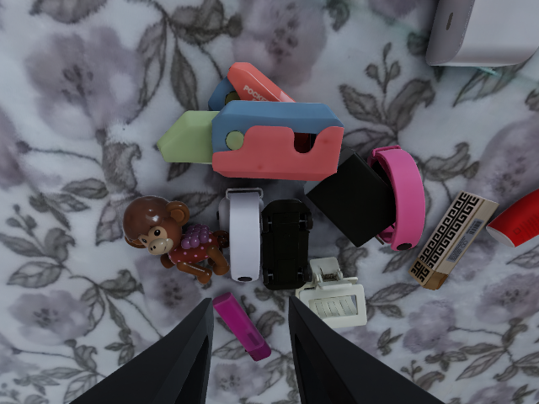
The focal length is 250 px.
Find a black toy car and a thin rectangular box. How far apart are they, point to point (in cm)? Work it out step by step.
Black toy car: pixel (278, 249), depth ≈ 18.2 cm
Thin rectangular box: pixel (433, 274), depth ≈ 20.2 cm
Gap in the image plane ≈ 12.9 cm
Depth gap = 20.2 - 18.2 = 2.0 cm
Straight-line distance = sqrt(gap in the image plane^2 + depth gap^2) = sqrt(12.9^2 + 2.0^2) = 13.1 cm
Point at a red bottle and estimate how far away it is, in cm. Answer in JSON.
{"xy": [538, 220], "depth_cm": 18.5}
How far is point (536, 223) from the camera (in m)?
0.186
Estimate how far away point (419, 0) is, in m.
0.151
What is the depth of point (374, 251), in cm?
21.6
